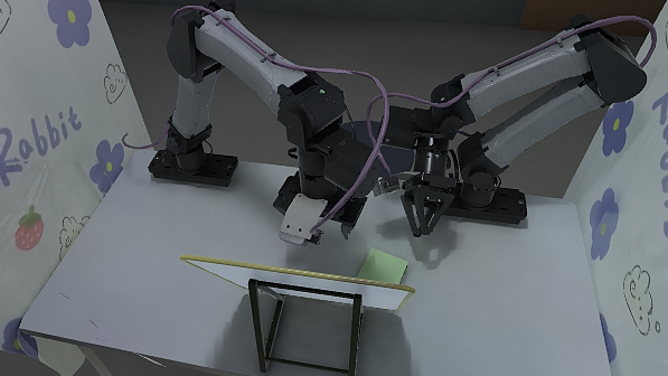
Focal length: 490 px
How much more depth does the spot at pixel (147, 273) have than the black whiteboard stand seen at (259, 331)? A rough figure will do. Write numbers in words. twenty-one centimetres
Pick the farther one: the spot at pixel (228, 246) or the spot at pixel (311, 157). the spot at pixel (228, 246)
Quick one: depth of the spot at pixel (420, 319)? A rough figure will do. Write numbers in words. eighty-nine centimetres
Please report the distance between the lens and the spot at pixel (167, 114). A rough figure will do. Write numbers in words. two hundred fifty-one centimetres
Tell me how far into the scene the spot at pixel (375, 116) sits, measured from the camera. A rough figure will do. Write numbers in words. two hundred forty-nine centimetres
